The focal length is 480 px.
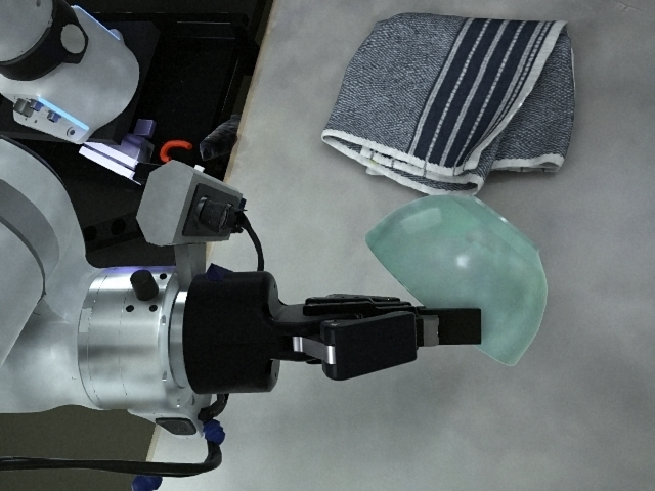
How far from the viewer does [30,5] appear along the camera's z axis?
0.554m

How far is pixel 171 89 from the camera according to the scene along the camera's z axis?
73.5 cm

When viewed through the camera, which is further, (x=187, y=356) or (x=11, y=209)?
(x=187, y=356)

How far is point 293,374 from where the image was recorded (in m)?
0.570

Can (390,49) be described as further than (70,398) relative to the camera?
Yes

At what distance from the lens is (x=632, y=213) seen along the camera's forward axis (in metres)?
0.508

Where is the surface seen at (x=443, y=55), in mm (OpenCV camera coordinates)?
(136, -223, 569)

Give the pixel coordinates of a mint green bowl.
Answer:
(477, 256)

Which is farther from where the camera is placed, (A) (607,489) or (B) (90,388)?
(A) (607,489)

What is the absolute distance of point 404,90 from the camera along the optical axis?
575 mm

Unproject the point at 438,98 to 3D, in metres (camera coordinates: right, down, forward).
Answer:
(0.128, -0.170, 0.560)

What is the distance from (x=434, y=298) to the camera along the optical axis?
303mm

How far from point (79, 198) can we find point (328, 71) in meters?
0.432

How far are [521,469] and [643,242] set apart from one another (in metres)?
0.261

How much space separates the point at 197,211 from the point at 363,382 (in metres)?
0.347

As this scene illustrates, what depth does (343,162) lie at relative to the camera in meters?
0.624

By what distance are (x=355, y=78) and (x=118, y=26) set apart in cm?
40.9

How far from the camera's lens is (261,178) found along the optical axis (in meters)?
0.654
